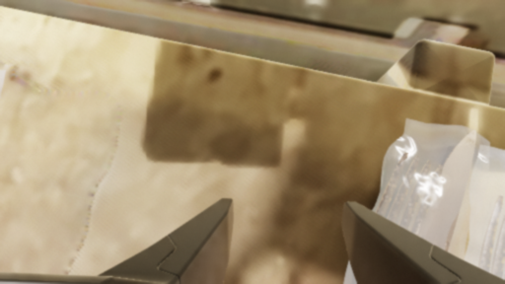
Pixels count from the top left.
the point at column 62, row 261 observed depth	143 mm.
the point at column 62, row 261 lateral position vs fingertips	Left 104 mm.
left or right from the jaws to the point at column 354, row 177	Right.
side shift to align with the point at column 314, row 107	Right 15 mm.
Wrist-cam up/down from the gripper's centerline toward the point at column 62, row 261	Down.
